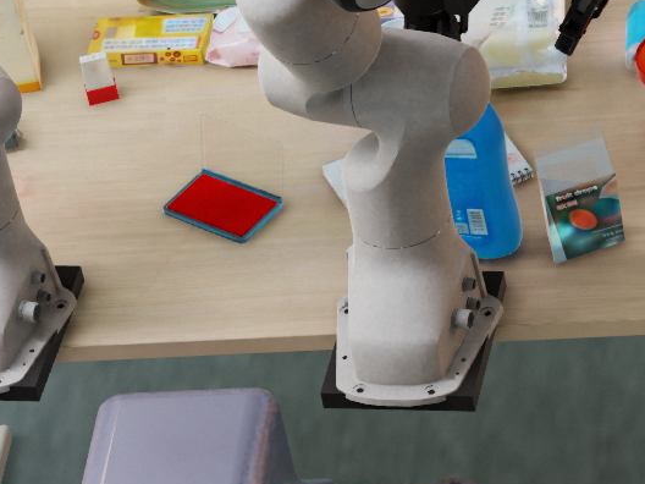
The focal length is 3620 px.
Depth estimate for the red capped stamp near (98, 77), please.
Answer:
14.5 feet
What's the as-the-crow-flies distance from the red capped stamp near (98, 77) to the clear container near (566, 221)?
Answer:
2.3 feet
How far does the spot at (613, 192) sit from the spot at (88, 213)?
Answer:
2.1 feet
